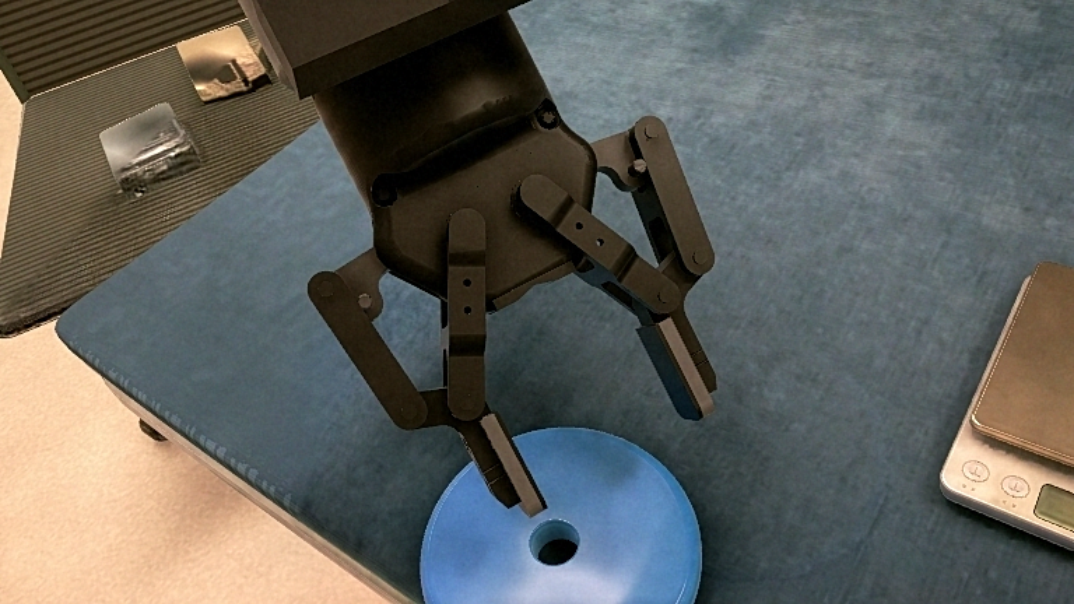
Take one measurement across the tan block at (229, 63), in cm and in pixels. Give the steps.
Real size ~ 10.0 cm
Endpoints: (189, 75), (257, 55)
Apparent size = sqrt((257 - 189)**2 + (75 - 55)**2) = 71 px
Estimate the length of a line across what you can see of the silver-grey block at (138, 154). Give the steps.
Real size ~ 10.1 cm
Endpoints: (110, 168), (185, 133)
Apparent size = sqrt((185 - 110)**2 + (168 - 133)**2) = 83 px
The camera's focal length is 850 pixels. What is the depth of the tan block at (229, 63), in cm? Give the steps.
Distance from the camera = focal length * real size / apparent size = 850 * 10.0 / 71 = 119.7 cm
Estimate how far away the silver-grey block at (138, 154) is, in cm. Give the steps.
Distance from the camera = focal length * real size / apparent size = 850 * 10.1 / 83 = 103.4 cm
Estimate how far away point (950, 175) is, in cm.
44.1
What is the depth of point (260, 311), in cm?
46.1
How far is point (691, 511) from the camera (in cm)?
32.3
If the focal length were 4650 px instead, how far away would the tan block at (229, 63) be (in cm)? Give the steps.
Distance from the camera = focal length * real size / apparent size = 4650 * 10.0 / 71 = 654.9 cm
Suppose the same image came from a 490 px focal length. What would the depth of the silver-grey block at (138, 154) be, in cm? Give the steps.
Distance from the camera = focal length * real size / apparent size = 490 * 10.1 / 83 = 59.6 cm
